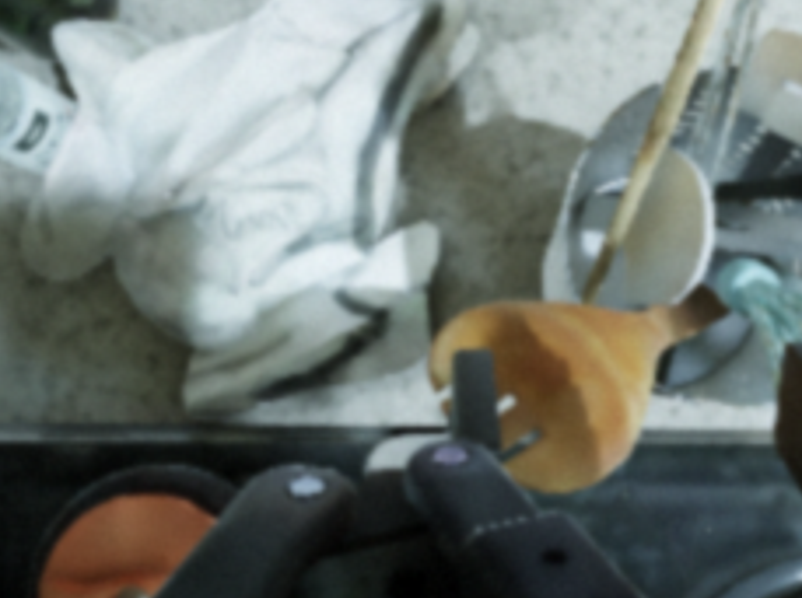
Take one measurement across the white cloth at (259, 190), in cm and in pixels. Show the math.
Actual size ~ 18.5 cm
Edges: (226, 28), (301, 391)
Size in pixels = sqrt((301 - 226)**2 + (391 - 28)**2) = 371 px
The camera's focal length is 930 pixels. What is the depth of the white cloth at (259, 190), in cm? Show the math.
Distance from the camera = focal length * actual size / size in pixels = 930 * 18.5 / 371 = 46.4 cm
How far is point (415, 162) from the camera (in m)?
0.503
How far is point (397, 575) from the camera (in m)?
0.115
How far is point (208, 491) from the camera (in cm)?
29.0
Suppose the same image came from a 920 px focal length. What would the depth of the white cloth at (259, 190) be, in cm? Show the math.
Distance from the camera = focal length * actual size / size in pixels = 920 * 18.5 / 371 = 45.9 cm
